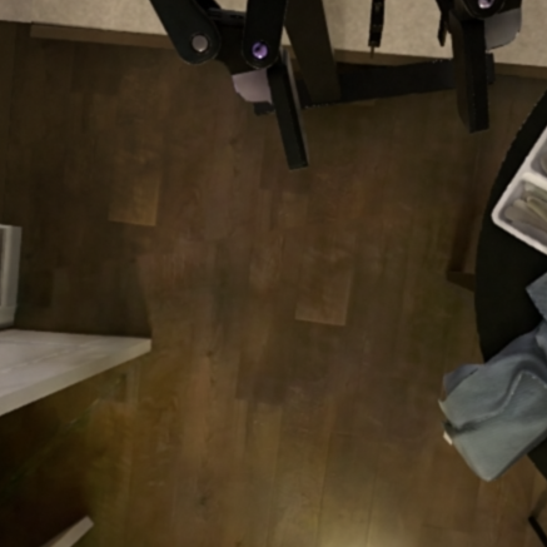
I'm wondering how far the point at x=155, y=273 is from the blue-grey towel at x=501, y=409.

Approximately 119 centimeters.

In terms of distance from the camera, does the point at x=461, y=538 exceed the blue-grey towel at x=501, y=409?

yes

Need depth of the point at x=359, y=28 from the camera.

Looks like 185 centimeters.

